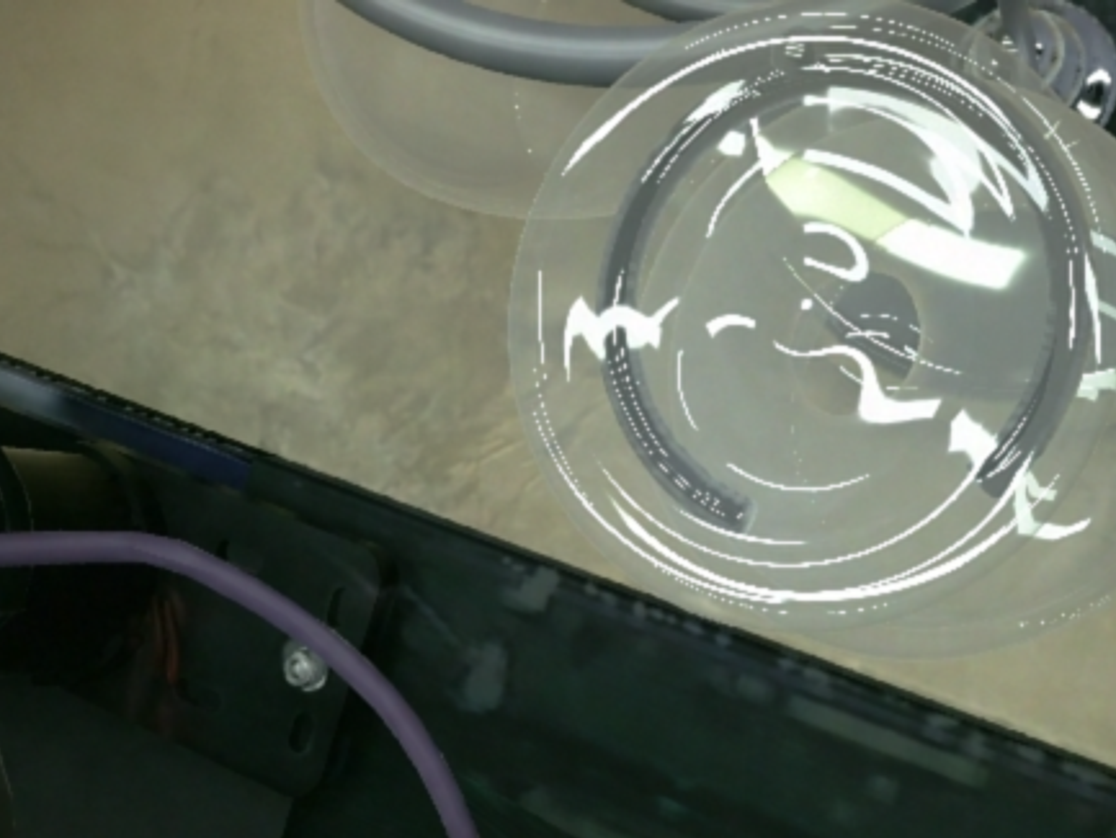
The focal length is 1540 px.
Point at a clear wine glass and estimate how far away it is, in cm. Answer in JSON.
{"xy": [746, 351], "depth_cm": 13.9}
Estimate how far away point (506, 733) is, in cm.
40.6
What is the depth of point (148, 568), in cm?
42.9
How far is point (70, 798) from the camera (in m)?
0.447
